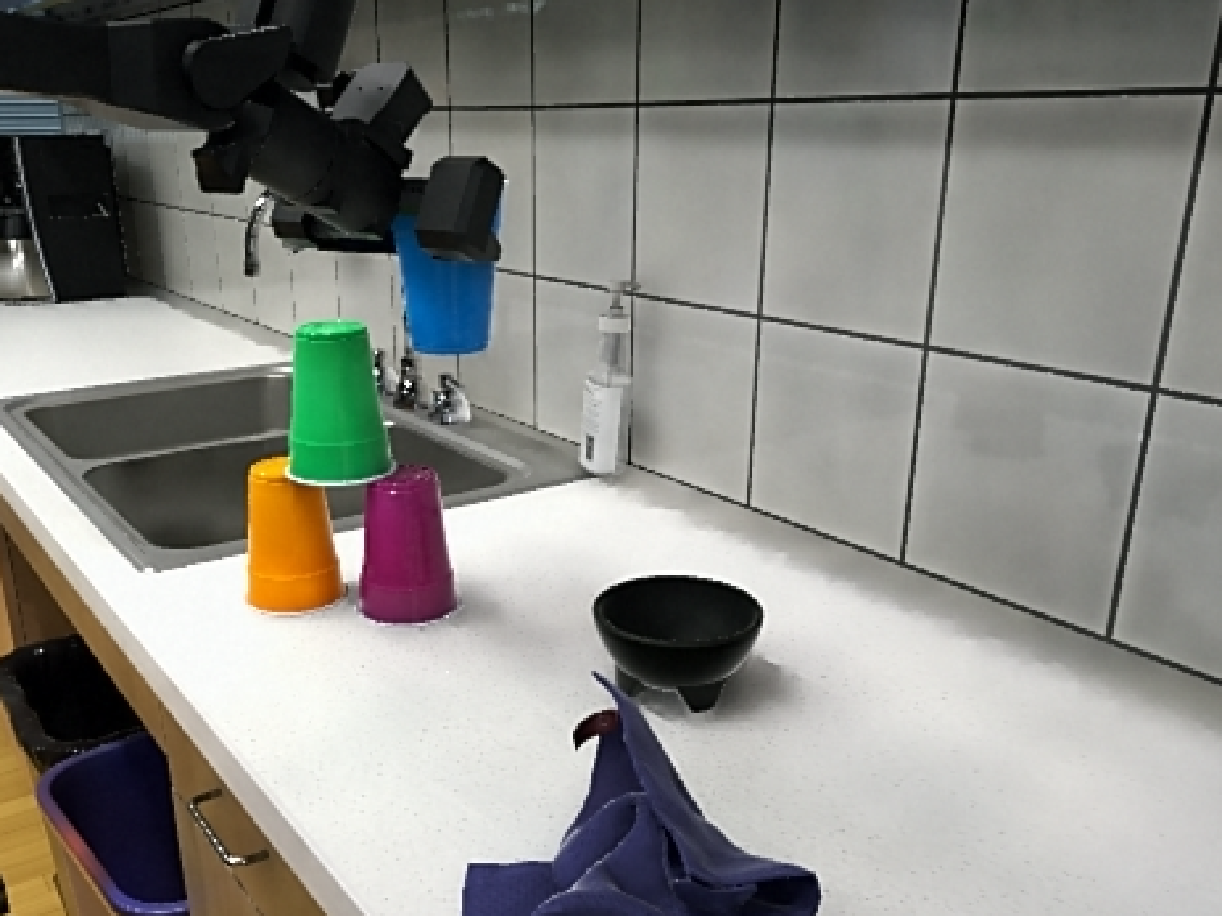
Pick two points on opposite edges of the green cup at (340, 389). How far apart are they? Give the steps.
Real span ≈ 13.0 cm
Endpoints: (340, 322), (340, 485)
Span in pixels = 485 - 322 = 163 px
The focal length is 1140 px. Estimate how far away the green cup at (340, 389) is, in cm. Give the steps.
Depth = focal length × real span / span in pixels = 1140 × 13.0 / 163 = 90.9 cm
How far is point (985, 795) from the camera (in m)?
0.703
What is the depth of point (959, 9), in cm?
89.3
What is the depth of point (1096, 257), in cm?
84.3
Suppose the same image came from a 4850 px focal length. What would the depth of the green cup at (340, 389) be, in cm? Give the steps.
Depth = focal length × real span / span in pixels = 4850 × 13.0 / 163 = 386.8 cm
